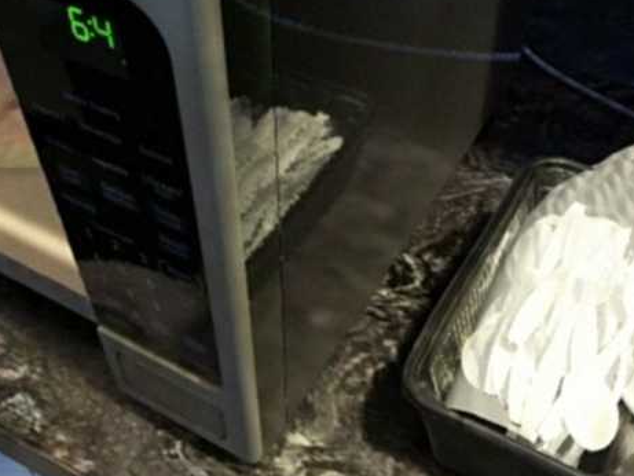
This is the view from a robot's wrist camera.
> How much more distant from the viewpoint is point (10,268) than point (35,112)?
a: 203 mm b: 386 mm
a
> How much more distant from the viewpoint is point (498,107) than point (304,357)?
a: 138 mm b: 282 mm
b
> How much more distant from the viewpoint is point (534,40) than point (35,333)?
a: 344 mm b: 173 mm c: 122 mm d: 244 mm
d
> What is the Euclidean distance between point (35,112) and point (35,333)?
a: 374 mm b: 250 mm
b
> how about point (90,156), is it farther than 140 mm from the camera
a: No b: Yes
b
